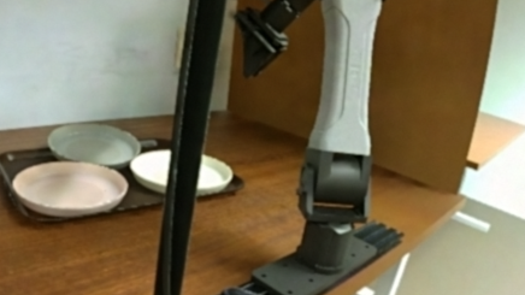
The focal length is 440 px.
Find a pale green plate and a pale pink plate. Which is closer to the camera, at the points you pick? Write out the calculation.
Pale green plate: pixel (96, 148), depth: about 86.5 cm
Pale pink plate: pixel (104, 192), depth: about 70.1 cm
Compare the depths: 70.1 < 86.5
Closer to the camera: pale pink plate
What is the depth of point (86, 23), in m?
1.021
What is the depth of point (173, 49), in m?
1.225
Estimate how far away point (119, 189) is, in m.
0.711
